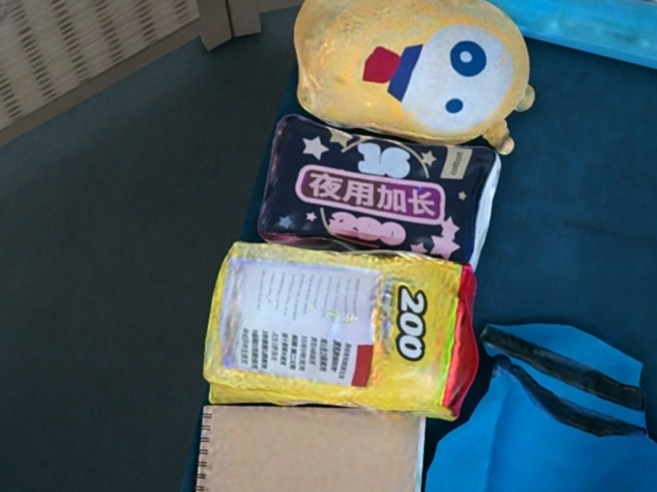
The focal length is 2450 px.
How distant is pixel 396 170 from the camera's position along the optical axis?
165.9cm

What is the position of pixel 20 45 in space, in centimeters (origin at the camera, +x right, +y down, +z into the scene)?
(-29.8, -19.4, 236.1)

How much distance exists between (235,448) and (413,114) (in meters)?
0.257

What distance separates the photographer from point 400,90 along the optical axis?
5.407 feet

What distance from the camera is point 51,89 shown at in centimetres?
249.1

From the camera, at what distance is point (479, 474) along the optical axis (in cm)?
162.3

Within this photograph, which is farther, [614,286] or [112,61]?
[112,61]

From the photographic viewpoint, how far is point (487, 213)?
1.677 meters

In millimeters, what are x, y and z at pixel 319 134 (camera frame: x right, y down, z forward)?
(-6, -76, 1668)

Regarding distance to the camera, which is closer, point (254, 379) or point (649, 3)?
point (254, 379)

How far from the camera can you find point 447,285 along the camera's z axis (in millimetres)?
1622

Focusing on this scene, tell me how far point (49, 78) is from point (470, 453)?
0.968 m

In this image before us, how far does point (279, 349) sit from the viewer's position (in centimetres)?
161.0

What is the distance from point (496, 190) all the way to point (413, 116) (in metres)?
0.094

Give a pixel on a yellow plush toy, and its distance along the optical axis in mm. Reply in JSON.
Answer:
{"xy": [399, 67], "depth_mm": 1640}

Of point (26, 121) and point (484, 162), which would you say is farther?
point (26, 121)

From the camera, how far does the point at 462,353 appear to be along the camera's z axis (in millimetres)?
1605
